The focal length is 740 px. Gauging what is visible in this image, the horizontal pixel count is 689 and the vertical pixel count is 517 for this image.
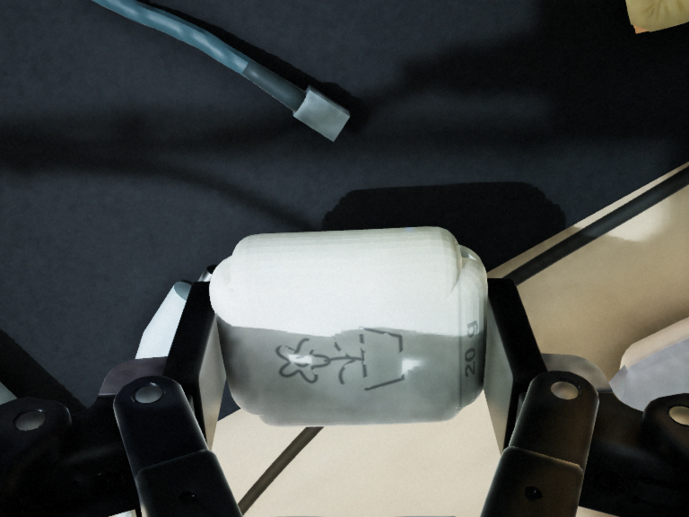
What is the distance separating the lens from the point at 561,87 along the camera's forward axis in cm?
18.1

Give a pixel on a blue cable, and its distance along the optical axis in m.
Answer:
(289,94), 0.169 m

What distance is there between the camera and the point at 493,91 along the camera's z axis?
18.1 centimetres

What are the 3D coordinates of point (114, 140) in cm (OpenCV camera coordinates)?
(-5.8, -3.0, 18.5)

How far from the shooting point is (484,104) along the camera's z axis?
7.20 inches

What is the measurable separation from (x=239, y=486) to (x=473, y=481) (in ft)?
0.264

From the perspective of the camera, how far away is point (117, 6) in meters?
0.165

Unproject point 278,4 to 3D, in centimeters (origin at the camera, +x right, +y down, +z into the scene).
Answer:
(-1.5, -5.9, 17.0)

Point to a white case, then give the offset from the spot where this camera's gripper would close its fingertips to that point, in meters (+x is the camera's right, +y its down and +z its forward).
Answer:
(394, 309), offset (0.008, 0.000, -0.028)

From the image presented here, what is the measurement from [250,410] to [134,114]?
0.078 meters

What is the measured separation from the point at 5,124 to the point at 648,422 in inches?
6.27

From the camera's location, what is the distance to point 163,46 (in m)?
0.174

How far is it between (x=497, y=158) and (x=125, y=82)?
9.5cm

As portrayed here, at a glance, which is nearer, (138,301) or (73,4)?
(73,4)

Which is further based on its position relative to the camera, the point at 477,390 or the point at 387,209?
the point at 387,209

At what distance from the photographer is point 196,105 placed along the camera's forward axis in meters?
0.181

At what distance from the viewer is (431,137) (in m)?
0.187

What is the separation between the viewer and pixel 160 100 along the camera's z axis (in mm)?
181

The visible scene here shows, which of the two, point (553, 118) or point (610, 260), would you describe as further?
point (610, 260)
